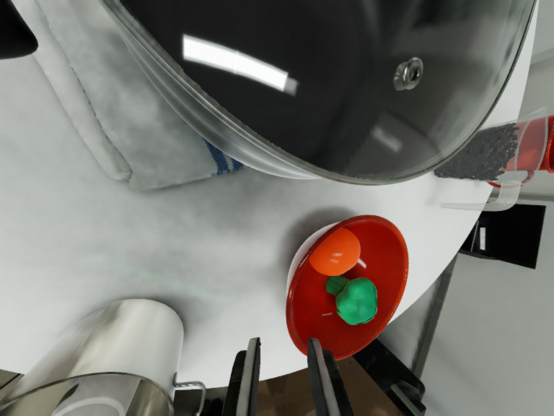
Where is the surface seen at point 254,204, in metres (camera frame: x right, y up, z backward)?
(-0.023, 0.004, -0.174)

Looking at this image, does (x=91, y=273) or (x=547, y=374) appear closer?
(x=91, y=273)

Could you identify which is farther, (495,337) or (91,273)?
(495,337)

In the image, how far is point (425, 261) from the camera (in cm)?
31.2

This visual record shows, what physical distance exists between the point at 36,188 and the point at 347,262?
24.7cm

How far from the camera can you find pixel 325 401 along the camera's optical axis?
0.073m

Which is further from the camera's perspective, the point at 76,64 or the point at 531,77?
the point at 531,77

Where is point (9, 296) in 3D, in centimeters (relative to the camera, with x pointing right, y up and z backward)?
(-19.2, -6.3, -11.9)

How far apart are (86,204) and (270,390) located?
1.514ft

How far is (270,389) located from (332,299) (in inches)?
11.79

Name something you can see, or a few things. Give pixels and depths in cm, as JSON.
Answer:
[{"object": "green toy vegetable", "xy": [360, 309], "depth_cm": 17.6}, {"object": "clear measuring cup", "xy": [489, 144], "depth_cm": 20.5}]

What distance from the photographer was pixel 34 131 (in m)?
0.111

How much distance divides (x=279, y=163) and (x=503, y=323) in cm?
97.0

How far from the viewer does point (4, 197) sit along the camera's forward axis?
111 millimetres

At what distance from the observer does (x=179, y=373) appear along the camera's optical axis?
17.4 cm

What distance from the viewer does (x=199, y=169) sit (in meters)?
0.144

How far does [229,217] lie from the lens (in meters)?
0.167

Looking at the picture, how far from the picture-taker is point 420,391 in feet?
1.987
